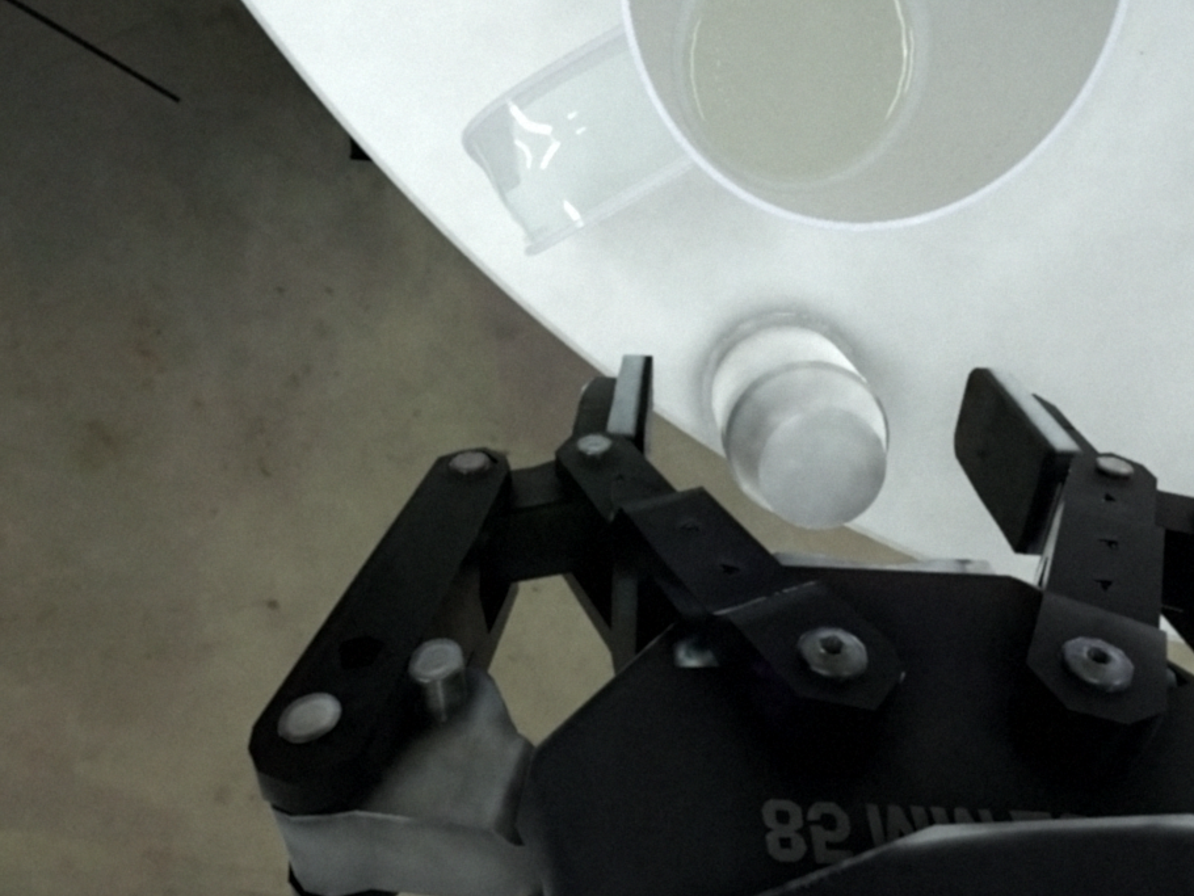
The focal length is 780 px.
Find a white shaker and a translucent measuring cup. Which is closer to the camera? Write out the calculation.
White shaker: at (836, 441), depth ≈ 16.0 cm
Translucent measuring cup: at (899, 70), depth ≈ 20.5 cm
Compare the depths: 16.0 < 20.5
Answer: white shaker
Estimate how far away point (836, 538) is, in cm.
102.4
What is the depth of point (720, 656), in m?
0.082
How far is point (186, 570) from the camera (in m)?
1.047
